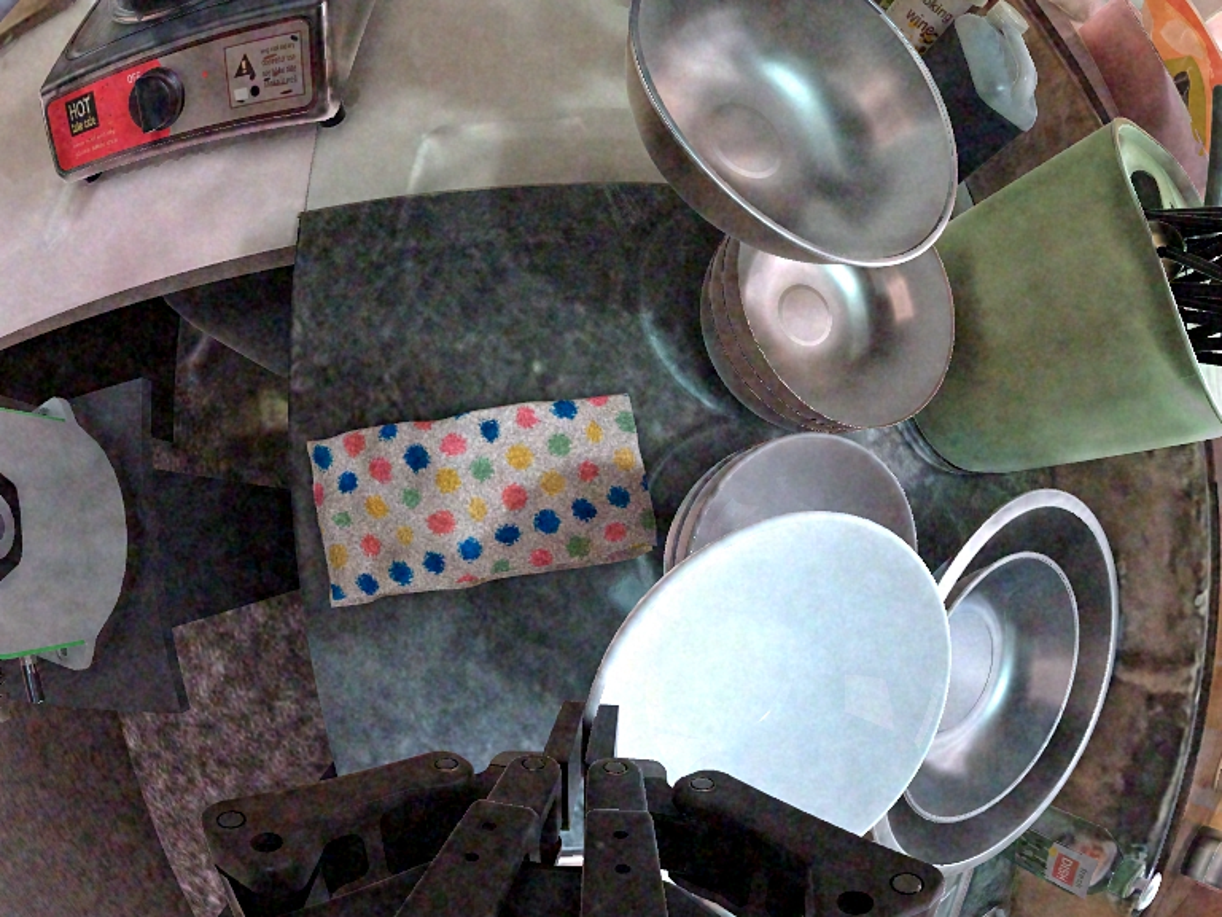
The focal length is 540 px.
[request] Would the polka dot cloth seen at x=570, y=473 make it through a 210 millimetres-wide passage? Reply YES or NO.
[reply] YES
